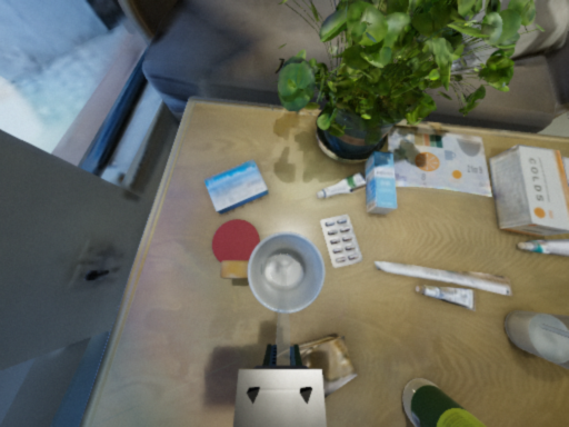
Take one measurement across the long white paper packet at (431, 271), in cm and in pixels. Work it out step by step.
Physical size ≈ 23.6 cm
Opposite edges: (377, 261), (511, 286)
Size in pixels = √((511 − 377)² + (286 − 261)²) = 136 px
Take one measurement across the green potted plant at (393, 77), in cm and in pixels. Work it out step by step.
Physical size ≈ 29.0 cm
Opposite edges: (279, 77), (512, 77)
Size in pixels = 512 − 279 = 233 px
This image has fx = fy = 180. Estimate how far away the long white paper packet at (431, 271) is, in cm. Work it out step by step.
Depth = focal length × physical size / size in pixels = 180 × 23.6 / 136 = 31.2 cm
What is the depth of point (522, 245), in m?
0.34
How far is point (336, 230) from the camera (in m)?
0.34
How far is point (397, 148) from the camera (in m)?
0.40
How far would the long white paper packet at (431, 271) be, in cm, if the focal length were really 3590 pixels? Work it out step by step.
Depth = focal length × physical size / size in pixels = 3590 × 23.6 / 136 = 623.0 cm
